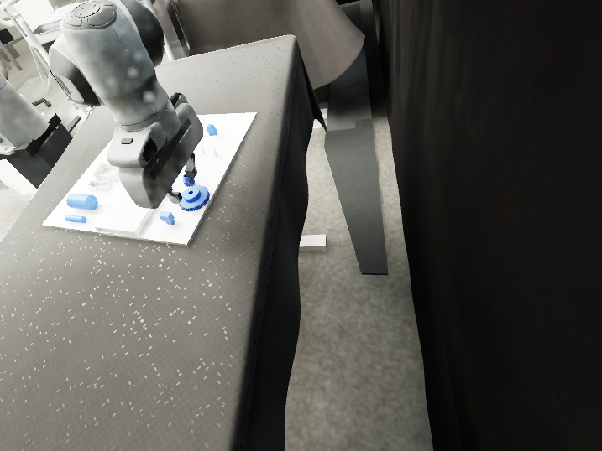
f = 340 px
Query: Give me the depth of the large blue gear at pixel [199, 195]. (in cm) No need to be exact.
Result: 64
Query: Give me the depth of the spot at pixel [308, 251]. (in cm) No need to be exact.
Result: 154
Query: Give me the depth of the dark grey strip at pixel [348, 90]. (in cm) No need to be exact.
Result: 228
Query: Give me the depth of the spot at pixel [423, 402]. (in cm) No need to be exact.
Result: 109
Query: Give me the depth of the spot at pixel [49, 284]. (in cm) No need to be exact.
Result: 58
